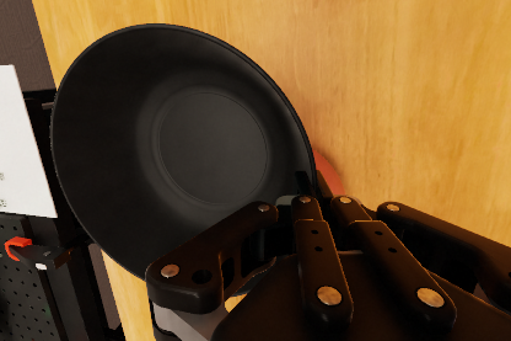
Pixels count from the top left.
Question: pointing at the clamp located at [36, 252]: required horizontal and vertical move
[cm] Just the number. Positive means left and down.
Answer: +32.5, +17.9

Question: Still short of the clamp located at [36, 252] after the jaws advance 9 cm straight ahead?
Answer: Yes.

